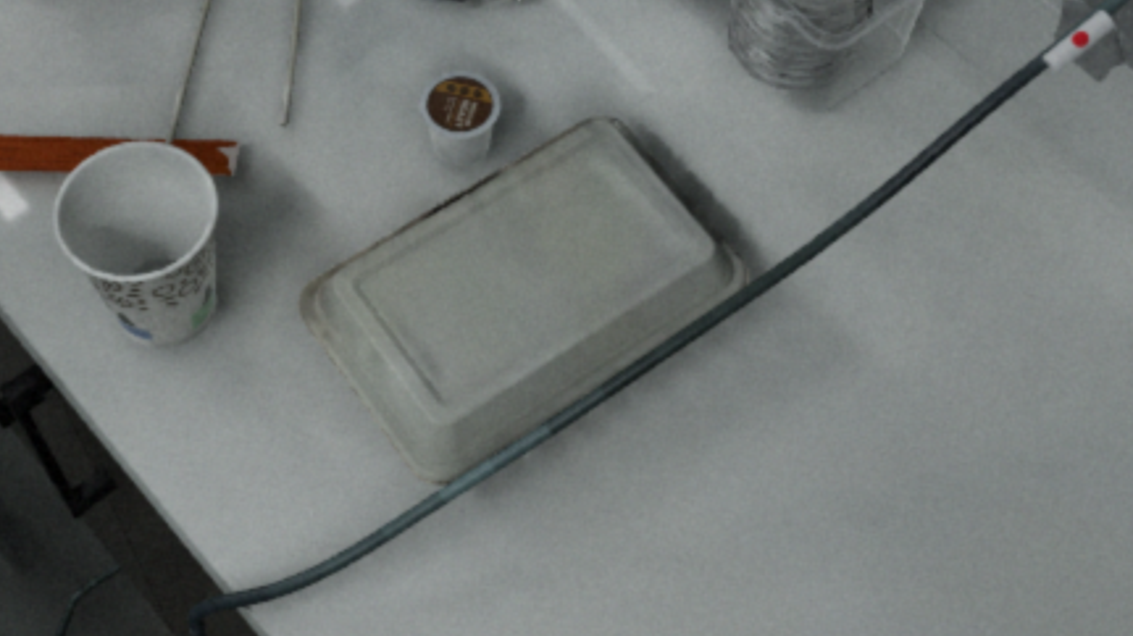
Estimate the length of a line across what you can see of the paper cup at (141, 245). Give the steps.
Actual size ≈ 8.3 cm
Edges: (61, 245), (214, 245)
Size in pixels = 214 − 61 = 153 px
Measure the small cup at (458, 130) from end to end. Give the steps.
Actual size ≈ 6.0 cm
Edges: (458, 70), (458, 164)
Size in pixels = 164 − 70 = 94 px
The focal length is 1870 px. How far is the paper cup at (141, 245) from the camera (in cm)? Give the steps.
Distance = focal length × actual size / size in pixels = 1870 × 8.3 / 153 = 101.4 cm
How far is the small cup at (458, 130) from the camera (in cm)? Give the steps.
Distance = focal length × actual size / size in pixels = 1870 × 6.0 / 94 = 119.4 cm
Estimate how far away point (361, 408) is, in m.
1.104
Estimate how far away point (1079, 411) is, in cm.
112.4
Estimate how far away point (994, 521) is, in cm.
108.5
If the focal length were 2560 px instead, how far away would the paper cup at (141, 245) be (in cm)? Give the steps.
Distance = focal length × actual size / size in pixels = 2560 × 8.3 / 153 = 138.9 cm
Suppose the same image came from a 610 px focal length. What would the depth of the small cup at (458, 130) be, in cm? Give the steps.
Distance = focal length × actual size / size in pixels = 610 × 6.0 / 94 = 38.9 cm
